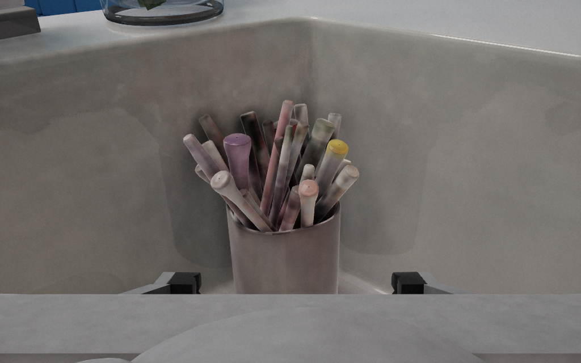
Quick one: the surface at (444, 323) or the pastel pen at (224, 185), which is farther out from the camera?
The pastel pen at (224, 185)

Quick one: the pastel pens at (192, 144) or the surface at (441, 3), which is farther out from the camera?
The surface at (441, 3)

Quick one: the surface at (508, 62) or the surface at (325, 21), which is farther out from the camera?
The surface at (325, 21)

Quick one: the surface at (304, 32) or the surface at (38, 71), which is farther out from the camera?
The surface at (304, 32)

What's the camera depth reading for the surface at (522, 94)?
24.7 centimetres

